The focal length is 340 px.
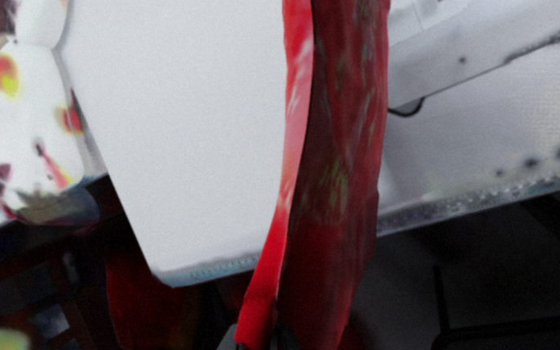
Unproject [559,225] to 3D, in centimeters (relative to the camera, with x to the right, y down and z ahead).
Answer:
(50.7, 9.3, 64.1)

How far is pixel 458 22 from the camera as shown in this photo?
30.0 centimetres

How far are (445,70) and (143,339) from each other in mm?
904

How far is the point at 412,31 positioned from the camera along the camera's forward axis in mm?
312

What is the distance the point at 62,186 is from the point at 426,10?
0.49 m

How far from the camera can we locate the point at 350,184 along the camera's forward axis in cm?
17.2

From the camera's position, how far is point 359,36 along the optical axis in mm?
158

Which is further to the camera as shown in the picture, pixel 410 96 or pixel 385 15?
pixel 410 96

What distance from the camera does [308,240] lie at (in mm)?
118

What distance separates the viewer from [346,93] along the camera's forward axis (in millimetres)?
135

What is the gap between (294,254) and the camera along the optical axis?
0.11 meters

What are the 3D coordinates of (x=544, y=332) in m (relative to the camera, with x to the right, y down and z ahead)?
(0.489, 0.293, 0.649)

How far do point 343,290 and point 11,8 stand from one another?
1.712 ft

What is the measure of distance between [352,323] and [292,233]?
44.79 inches

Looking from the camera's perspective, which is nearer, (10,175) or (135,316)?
(10,175)

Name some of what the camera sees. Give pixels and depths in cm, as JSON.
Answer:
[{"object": "red fabric", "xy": [306, 260], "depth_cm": 11.9}]

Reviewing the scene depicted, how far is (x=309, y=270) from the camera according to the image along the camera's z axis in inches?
4.79

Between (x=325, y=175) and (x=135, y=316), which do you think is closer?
(x=325, y=175)
